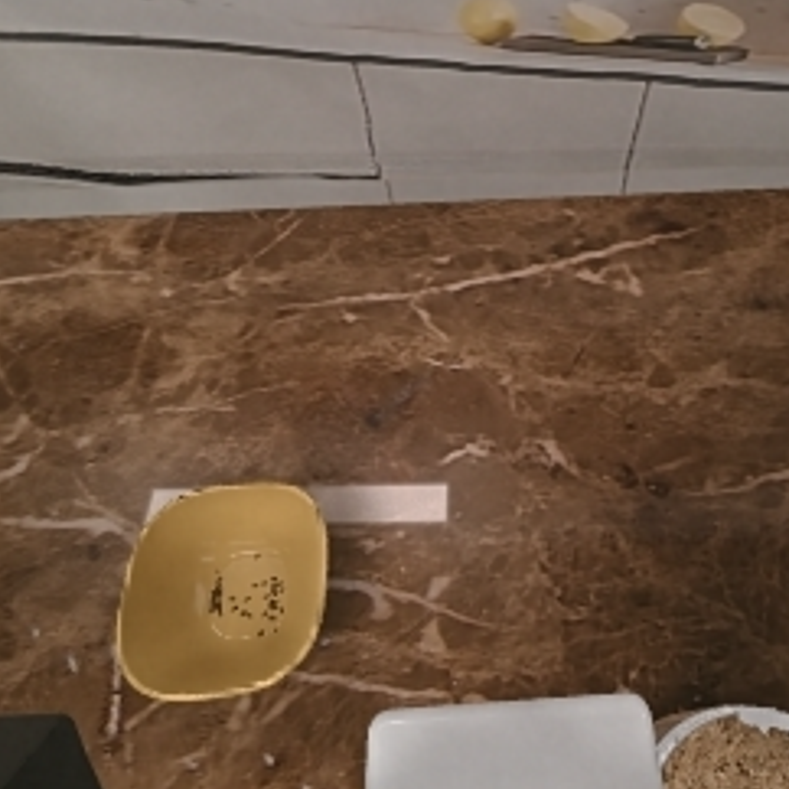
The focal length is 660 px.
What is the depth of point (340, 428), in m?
0.383
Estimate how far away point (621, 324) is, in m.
0.412
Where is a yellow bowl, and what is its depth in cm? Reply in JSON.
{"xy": [262, 559], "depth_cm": 34.1}
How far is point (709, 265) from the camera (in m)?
0.434
